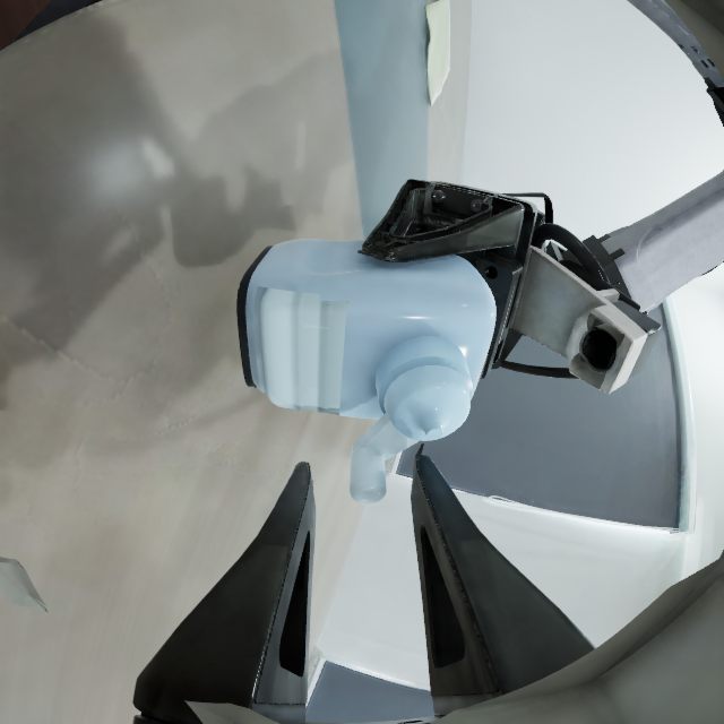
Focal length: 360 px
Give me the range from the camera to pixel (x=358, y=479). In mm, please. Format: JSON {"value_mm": 99}
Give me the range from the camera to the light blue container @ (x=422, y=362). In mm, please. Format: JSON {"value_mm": 99}
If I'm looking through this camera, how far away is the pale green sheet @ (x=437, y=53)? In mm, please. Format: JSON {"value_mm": 514}
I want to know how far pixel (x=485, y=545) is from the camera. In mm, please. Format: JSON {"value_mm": 62}
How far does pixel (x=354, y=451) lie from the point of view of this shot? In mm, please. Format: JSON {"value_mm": 109}
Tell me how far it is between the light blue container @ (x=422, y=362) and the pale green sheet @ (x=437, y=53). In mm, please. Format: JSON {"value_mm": 753}
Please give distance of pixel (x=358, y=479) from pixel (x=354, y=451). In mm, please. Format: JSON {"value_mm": 11}
